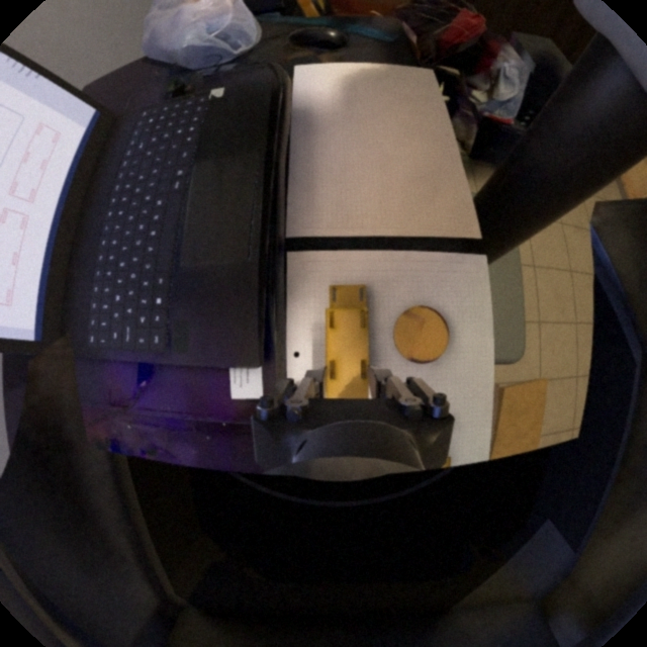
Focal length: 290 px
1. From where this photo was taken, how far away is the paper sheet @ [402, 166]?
About 0.296 metres from the camera.
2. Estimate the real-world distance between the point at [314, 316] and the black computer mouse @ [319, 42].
0.440 metres or so.
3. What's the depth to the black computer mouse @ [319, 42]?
0.315 metres, roughly.
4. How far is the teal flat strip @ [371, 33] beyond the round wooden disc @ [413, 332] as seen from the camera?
The teal flat strip @ [371, 33] sits 0.058 metres further back.
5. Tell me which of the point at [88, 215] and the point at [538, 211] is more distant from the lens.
The point at [538, 211], it's more distant.
